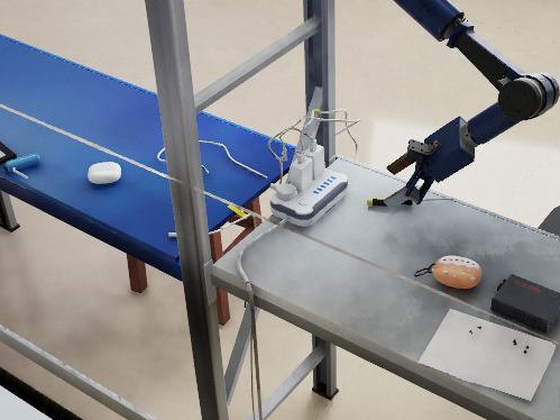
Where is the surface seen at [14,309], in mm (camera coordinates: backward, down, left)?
(-2577, 274, 734)

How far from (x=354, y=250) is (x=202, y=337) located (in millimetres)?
335

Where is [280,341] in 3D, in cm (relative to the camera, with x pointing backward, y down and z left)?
(-243.5, 34.5, 0.0)

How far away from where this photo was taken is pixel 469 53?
4.827 feet

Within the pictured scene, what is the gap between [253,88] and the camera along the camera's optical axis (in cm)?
348.3

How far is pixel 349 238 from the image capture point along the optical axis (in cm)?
164.3

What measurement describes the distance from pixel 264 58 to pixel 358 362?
3.436 ft

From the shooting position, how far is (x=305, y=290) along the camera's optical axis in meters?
1.541

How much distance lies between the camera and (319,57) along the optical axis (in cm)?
175.2

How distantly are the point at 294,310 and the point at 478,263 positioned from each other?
1.068 ft

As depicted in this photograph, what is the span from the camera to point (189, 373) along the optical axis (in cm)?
236.1

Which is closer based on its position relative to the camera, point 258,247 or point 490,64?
point 490,64

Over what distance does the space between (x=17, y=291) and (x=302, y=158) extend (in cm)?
127.4

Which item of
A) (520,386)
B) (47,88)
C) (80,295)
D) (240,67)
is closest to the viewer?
(520,386)

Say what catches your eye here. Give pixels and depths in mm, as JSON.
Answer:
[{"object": "orange earphone case", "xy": [470, 271], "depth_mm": 1516}, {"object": "white paper", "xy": [495, 344], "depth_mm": 1423}, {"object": "white power strip", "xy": [303, 215], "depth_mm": 1658}, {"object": "dark grey metal cover", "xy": [512, 301], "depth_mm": 1461}, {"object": "white charger", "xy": [303, 163], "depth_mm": 1688}, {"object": "flat black box", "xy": [0, 151], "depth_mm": 1921}]

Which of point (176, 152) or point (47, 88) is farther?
point (47, 88)

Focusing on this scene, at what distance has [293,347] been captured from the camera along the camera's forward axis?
241.7 cm

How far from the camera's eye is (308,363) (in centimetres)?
214.9
